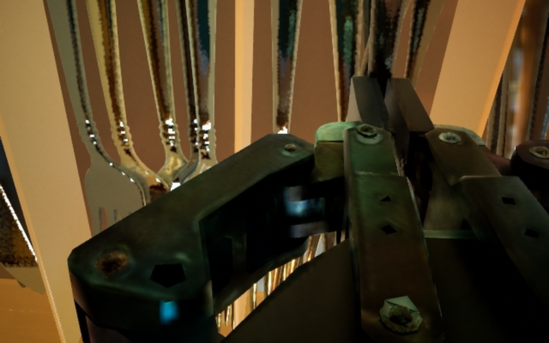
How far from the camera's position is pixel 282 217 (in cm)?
12.4

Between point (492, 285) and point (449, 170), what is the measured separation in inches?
1.18

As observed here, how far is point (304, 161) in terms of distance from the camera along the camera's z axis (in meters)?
0.114

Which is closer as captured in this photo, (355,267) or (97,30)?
(355,267)

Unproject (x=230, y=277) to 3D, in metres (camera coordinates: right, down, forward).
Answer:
(-0.009, 0.022, 0.111)

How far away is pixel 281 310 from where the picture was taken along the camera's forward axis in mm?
84

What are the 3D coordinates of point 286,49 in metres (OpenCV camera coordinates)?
(0.004, -0.040, 0.179)

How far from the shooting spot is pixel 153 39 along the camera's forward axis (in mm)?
178

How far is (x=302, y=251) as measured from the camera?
0.128m

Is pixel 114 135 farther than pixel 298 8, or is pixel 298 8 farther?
pixel 114 135

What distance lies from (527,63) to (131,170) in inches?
5.73

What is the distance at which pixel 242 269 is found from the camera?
113 mm

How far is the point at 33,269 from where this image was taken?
23.1cm

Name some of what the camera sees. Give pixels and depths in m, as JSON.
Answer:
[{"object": "large fork", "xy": [105, 186], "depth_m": 0.222}]

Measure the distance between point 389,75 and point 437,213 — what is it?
0.057 m

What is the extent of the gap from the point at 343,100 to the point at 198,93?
49 mm

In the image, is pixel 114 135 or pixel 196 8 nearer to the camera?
pixel 196 8

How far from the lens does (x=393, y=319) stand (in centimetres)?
7.2
